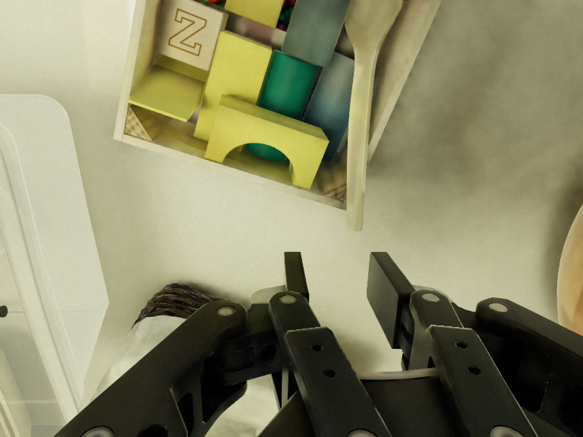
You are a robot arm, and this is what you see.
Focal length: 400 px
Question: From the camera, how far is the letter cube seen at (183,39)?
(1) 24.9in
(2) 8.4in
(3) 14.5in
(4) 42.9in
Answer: 2

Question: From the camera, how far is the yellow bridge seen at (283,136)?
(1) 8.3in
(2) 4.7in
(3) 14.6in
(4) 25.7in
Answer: 1

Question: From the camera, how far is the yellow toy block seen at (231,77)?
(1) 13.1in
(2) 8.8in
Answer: 2

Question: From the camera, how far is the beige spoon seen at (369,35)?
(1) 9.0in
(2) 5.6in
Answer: 1

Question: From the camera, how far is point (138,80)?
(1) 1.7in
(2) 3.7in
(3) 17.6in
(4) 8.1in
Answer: 4

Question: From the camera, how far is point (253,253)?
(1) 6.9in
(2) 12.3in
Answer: 2

